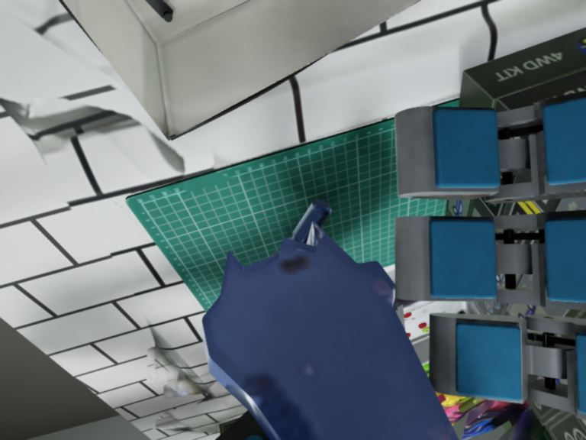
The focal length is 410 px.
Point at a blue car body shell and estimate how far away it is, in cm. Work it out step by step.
Location: (351, 347)
Edges: (229, 392), (400, 321)
Size in pixels = √((400 − 229)² + (392 − 321)²) = 185 px
True size ≈ 6.7 cm
Depth = focal length × true size ÷ size in pixels = 410 × 6.7 ÷ 185 = 14.8 cm
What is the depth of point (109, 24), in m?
0.226
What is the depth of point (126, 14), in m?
0.244
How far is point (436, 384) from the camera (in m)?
0.133
